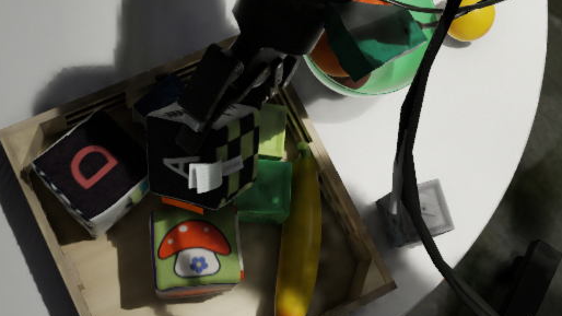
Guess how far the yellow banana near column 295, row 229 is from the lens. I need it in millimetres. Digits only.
765
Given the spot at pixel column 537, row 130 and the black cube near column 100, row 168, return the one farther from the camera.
spot at pixel column 537, row 130
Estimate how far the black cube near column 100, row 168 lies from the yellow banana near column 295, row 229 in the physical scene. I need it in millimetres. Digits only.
201
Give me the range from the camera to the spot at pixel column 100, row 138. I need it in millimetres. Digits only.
705
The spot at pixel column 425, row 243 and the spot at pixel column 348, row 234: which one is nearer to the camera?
spot at pixel column 425, row 243
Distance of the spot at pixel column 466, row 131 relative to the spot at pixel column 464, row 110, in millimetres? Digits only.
25
